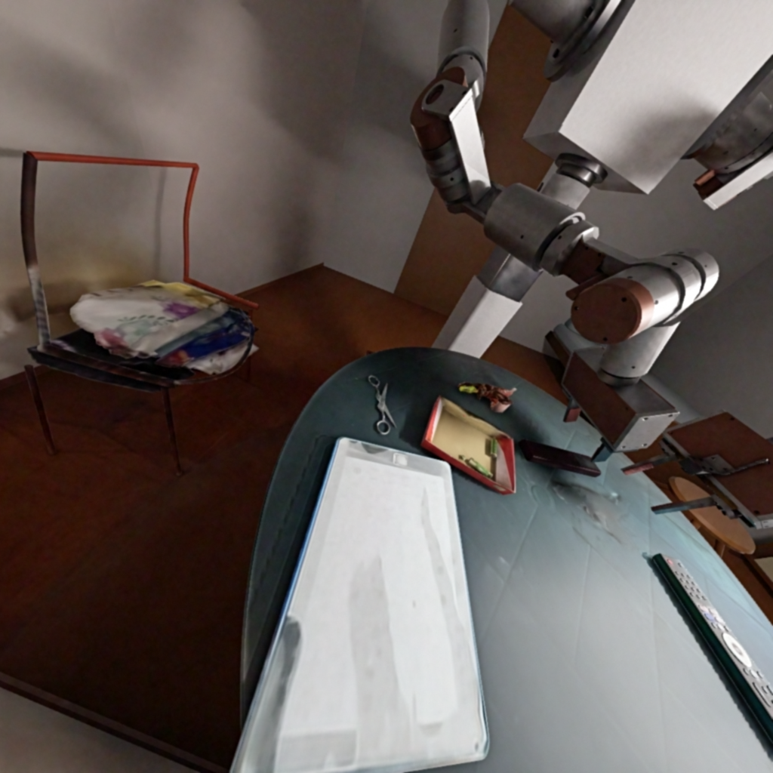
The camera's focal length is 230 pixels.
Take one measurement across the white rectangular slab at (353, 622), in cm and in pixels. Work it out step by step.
Actual size: about 19.2 cm
Edge pixels: (284, 600), (478, 662)
Apparent size = sqrt((478 - 284)^2 + (662 - 600)^2) = 204 px
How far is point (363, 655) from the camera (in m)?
0.196
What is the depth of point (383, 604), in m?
0.223
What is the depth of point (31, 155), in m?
0.463
